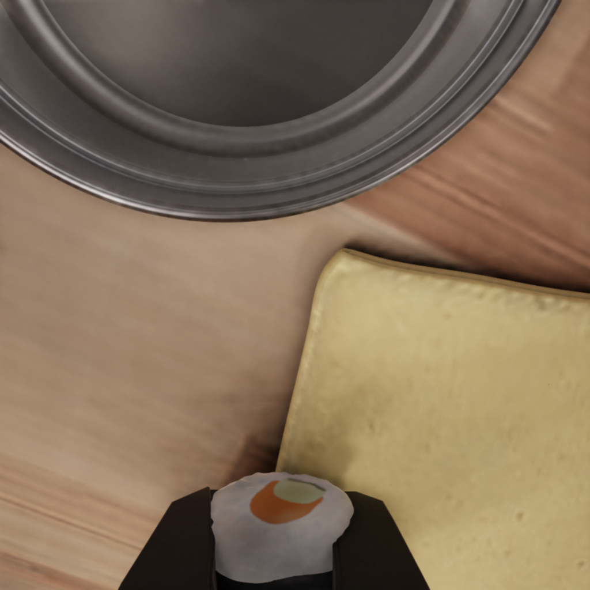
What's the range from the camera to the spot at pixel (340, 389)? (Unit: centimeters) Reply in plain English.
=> It's 12.5 centimeters away.
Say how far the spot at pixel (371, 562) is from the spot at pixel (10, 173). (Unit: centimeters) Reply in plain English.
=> It comes to 10.2 centimeters.
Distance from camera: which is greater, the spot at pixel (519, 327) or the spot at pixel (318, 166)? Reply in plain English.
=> It's the spot at pixel (519, 327).
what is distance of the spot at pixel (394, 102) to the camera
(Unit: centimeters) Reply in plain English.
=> It's about 10.4 centimeters away.
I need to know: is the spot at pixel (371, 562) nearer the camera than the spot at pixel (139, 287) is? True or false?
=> True.
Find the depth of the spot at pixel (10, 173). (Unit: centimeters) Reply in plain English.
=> Roughly 11.7 centimeters from the viewpoint.
